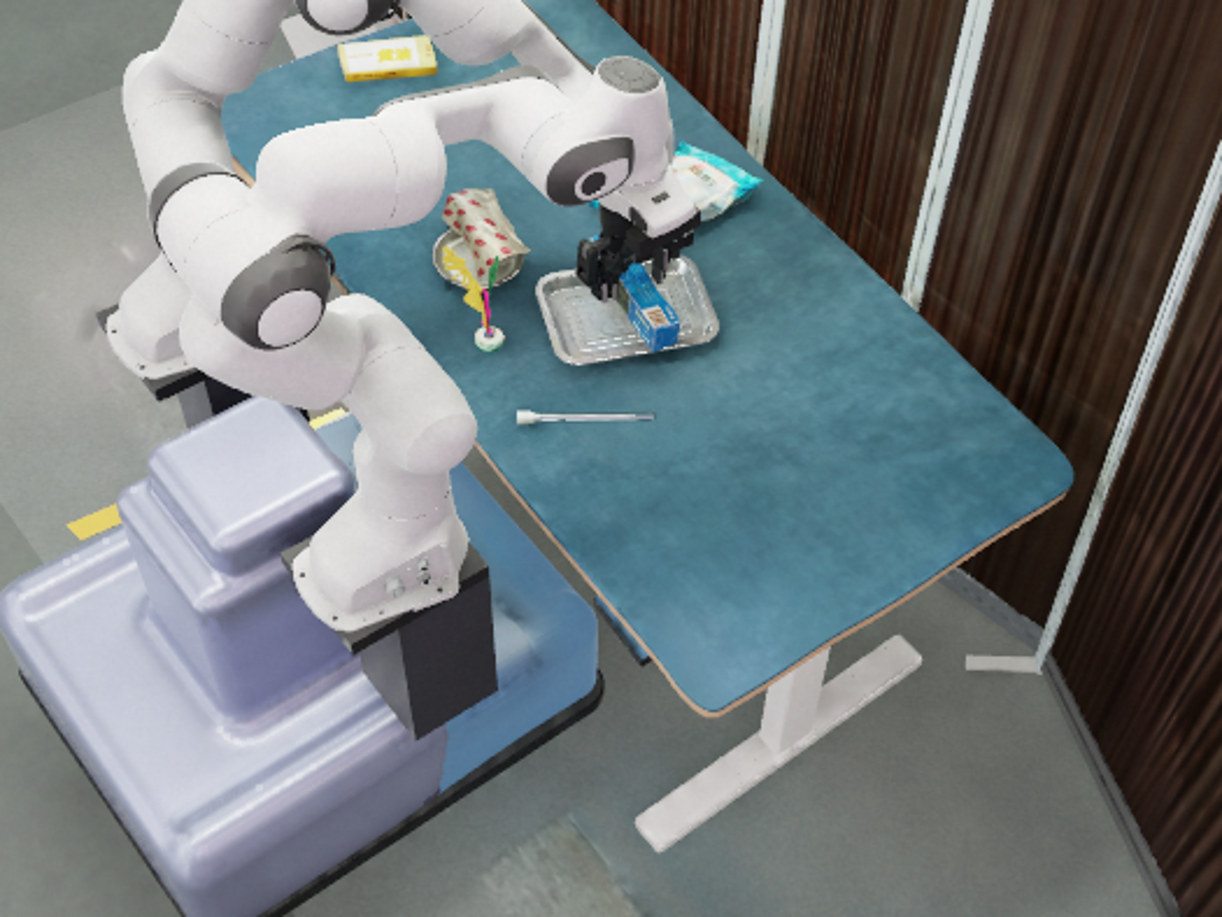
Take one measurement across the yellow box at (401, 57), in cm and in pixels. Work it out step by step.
Real size ≈ 15.2 cm
Edge pixels: (340, 63), (435, 54)
Apparent size = √((435 - 340)² + (63 - 54)²) = 95 px
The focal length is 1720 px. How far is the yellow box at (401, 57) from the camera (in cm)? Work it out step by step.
Depth = focal length · real size / apparent size = 1720 · 15.2 / 95 = 275.2 cm
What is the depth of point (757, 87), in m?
2.947
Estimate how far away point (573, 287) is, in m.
2.567
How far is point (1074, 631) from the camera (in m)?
2.936
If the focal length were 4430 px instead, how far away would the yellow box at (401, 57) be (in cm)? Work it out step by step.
Depth = focal length · real size / apparent size = 4430 · 15.2 / 95 = 708.8 cm
